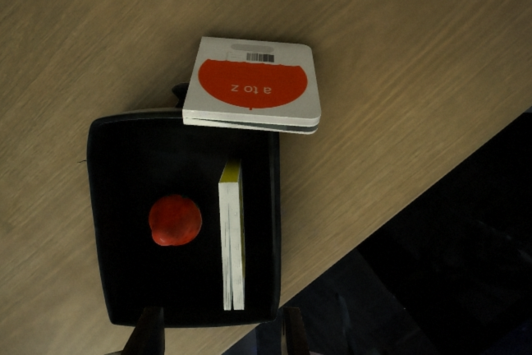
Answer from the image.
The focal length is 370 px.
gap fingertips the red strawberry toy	14.5 cm.
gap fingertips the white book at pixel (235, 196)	8.7 cm.
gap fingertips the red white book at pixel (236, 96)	15.0 cm.
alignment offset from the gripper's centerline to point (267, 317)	Right 2.6 cm, down 7.3 cm.
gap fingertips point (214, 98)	14.8 cm.
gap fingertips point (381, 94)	24.9 cm.
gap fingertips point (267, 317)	14.6 cm.
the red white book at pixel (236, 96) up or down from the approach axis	Up.
